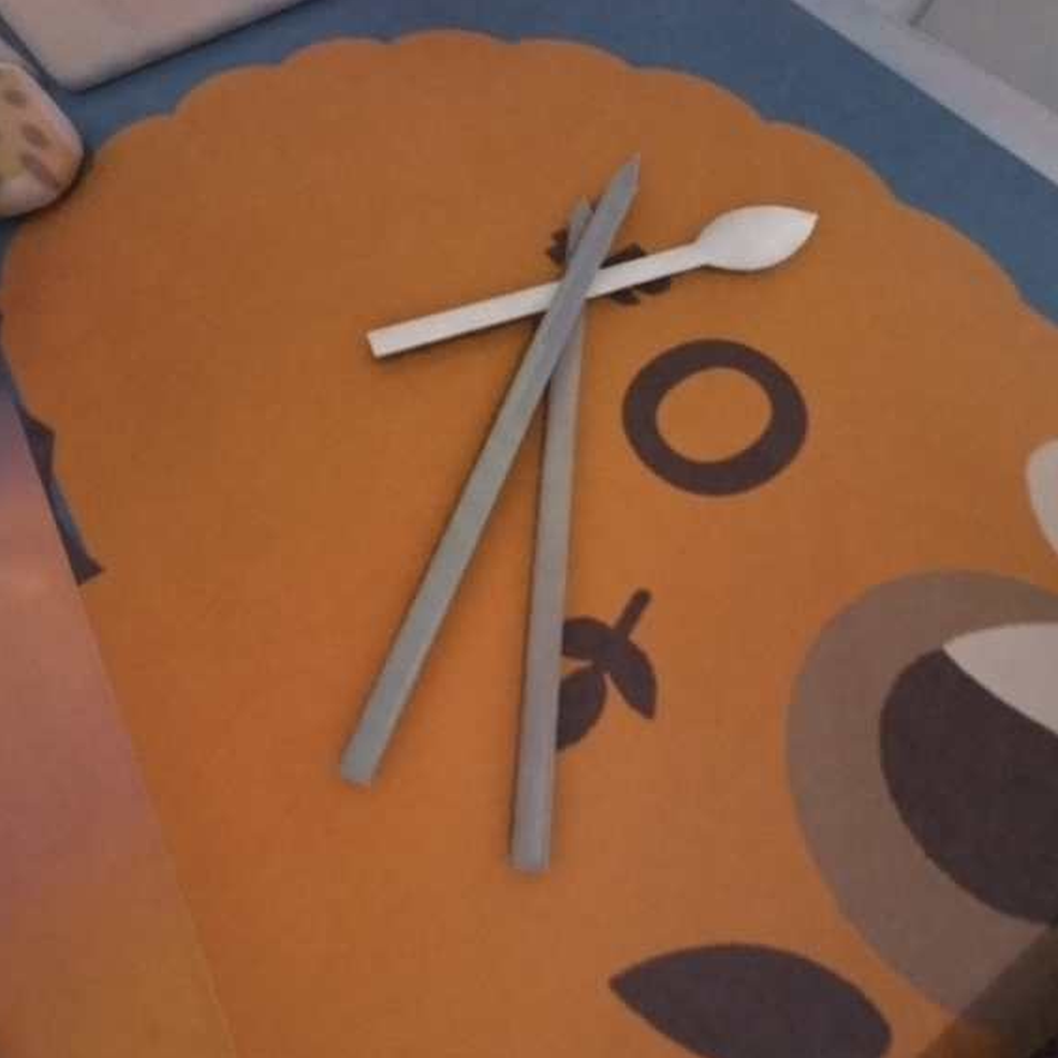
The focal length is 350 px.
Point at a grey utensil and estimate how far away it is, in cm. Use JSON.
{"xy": [377, 705], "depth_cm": 8.5}
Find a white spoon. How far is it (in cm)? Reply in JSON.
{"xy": [738, 240], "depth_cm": 11.3}
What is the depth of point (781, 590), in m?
0.093
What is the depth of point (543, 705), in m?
0.085
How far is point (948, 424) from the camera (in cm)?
10.3
